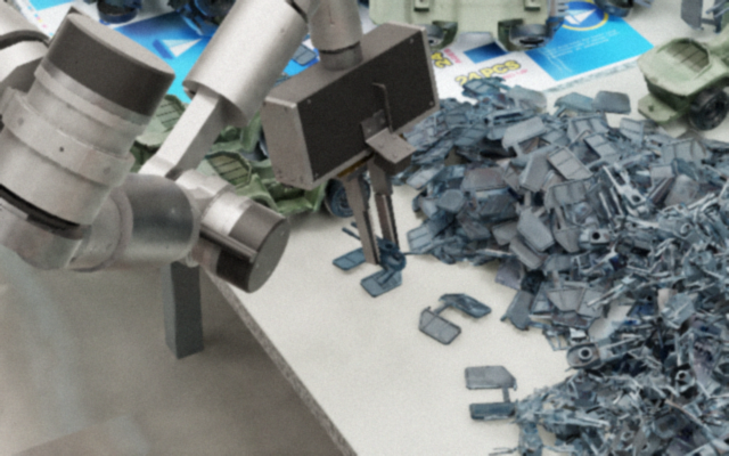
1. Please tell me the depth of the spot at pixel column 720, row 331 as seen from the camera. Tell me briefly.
About 182 cm.
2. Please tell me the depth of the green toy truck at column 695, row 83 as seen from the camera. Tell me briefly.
About 213 cm.
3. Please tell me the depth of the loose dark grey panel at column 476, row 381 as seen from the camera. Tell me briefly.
About 188 cm.
